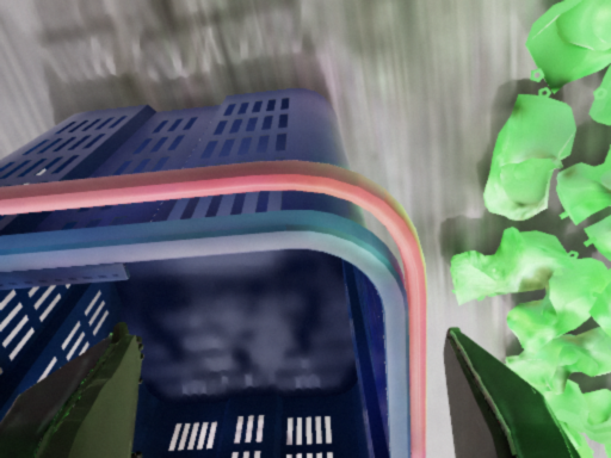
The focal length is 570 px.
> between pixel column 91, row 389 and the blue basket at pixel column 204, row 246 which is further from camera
The blue basket at pixel column 204, row 246
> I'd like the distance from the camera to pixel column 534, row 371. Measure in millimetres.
321 millimetres
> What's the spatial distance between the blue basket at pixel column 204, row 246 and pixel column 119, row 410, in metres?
0.046 metres
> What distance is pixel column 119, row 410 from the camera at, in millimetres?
88 millimetres
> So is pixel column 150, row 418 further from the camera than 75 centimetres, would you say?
No
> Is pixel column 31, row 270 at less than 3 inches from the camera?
No
